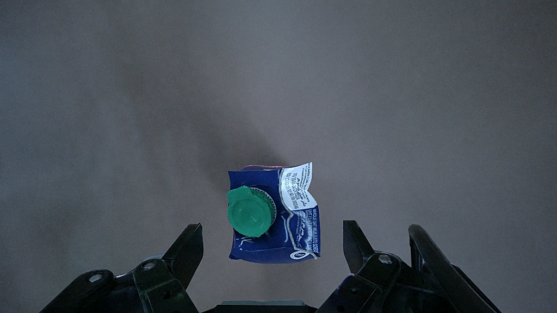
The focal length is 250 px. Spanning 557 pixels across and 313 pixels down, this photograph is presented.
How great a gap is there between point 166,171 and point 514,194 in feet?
1.710

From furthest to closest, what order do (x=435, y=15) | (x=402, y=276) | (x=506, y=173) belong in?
(x=435, y=15) → (x=506, y=173) → (x=402, y=276)

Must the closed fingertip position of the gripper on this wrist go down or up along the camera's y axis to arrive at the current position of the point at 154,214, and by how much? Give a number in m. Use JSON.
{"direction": "down", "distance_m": 0.042}

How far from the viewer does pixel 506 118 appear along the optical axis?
36.9cm

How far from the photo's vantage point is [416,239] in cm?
8.0

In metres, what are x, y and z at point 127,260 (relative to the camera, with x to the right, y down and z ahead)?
(-0.231, 0.158, 0.374)

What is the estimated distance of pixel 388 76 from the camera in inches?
15.02

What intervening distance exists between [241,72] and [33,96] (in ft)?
1.126

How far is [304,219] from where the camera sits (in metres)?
0.169

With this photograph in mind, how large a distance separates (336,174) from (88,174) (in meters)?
0.387

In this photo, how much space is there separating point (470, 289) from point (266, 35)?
16.38 inches

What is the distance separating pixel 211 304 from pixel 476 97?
0.506m

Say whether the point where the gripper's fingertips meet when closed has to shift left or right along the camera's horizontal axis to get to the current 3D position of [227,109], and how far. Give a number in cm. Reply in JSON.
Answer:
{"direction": "left", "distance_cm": 7.9}

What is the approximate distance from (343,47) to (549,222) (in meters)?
0.395

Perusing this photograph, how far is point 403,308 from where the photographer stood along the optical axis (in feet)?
0.316

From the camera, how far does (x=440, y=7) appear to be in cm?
38.7

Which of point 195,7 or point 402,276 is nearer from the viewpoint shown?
point 402,276

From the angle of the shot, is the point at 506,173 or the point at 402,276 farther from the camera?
the point at 506,173

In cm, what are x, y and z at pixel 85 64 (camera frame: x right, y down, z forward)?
(-31.7, -15.1, 40.3)

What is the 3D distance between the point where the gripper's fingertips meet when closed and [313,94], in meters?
0.271

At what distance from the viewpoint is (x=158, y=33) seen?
402mm

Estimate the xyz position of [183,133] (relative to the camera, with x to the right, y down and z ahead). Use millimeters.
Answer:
(-150, -36, 387)

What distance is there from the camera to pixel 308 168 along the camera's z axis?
0.564ft

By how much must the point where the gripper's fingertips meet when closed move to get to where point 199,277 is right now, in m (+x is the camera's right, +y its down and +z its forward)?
(-0.116, 0.133, 0.206)

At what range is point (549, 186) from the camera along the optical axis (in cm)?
35.9

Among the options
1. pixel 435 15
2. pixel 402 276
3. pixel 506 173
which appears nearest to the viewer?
pixel 402 276
